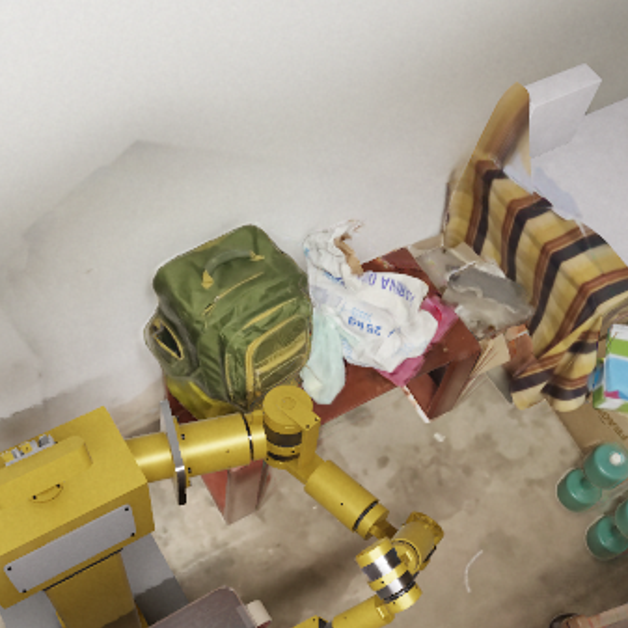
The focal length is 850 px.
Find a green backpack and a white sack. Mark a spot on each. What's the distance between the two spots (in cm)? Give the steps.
Green backpack: at (254, 297), depth ~ 190.7 cm
White sack: at (366, 310), depth ~ 220.6 cm
Difference in the image plane ~ 25.8 cm
Depth difference = 220.6 - 190.7 = 29.9 cm
Distance = sqrt(difference in the image plane**2 + depth difference**2) = sqrt(25.8**2 + 29.9**2) = 39.5 cm
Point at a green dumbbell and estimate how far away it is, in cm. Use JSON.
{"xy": [576, 494], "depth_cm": 260.6}
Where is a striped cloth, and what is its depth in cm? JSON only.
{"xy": [578, 302], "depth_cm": 228.8}
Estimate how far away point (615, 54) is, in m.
2.42
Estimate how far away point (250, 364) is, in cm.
192.0
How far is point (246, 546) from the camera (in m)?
2.48
